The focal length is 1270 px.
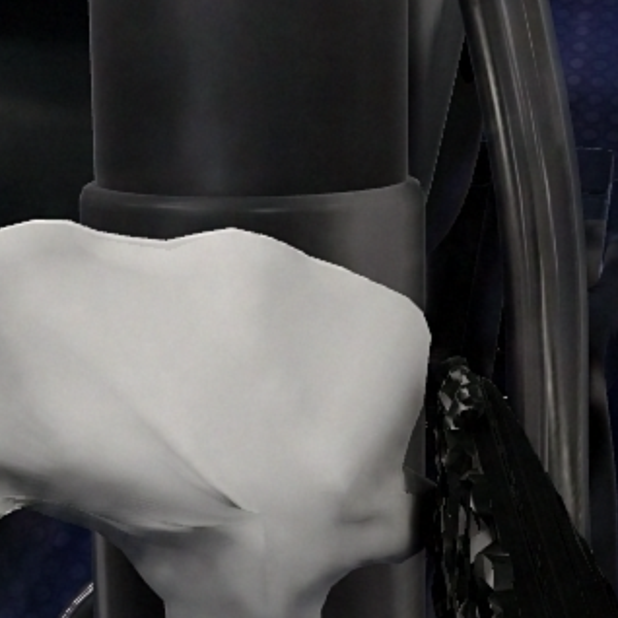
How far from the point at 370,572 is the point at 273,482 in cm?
5.5

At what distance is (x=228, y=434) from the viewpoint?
9.6 centimetres

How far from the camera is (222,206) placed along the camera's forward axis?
0.442 feet

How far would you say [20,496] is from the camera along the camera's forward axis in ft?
0.358

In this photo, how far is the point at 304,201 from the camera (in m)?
0.136

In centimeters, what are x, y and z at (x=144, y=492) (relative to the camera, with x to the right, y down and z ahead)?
(-1.3, 1.4, 9.8)

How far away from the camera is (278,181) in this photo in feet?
0.447

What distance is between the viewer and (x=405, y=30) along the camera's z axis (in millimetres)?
147

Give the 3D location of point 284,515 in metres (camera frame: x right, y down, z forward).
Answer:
(-0.002, 0.016, 0.097)

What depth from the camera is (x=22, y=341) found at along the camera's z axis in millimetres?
98

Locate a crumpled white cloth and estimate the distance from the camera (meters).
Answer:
[306,420], 0.097 meters

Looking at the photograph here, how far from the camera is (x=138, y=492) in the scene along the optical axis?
9.8 centimetres
